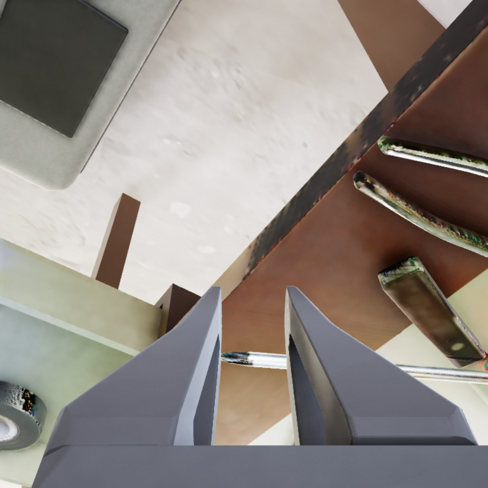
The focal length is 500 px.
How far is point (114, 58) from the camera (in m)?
0.707
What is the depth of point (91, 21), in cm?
67.2
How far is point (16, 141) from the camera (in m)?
0.794
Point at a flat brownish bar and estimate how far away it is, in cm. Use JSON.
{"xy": [448, 323], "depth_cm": 24.2}
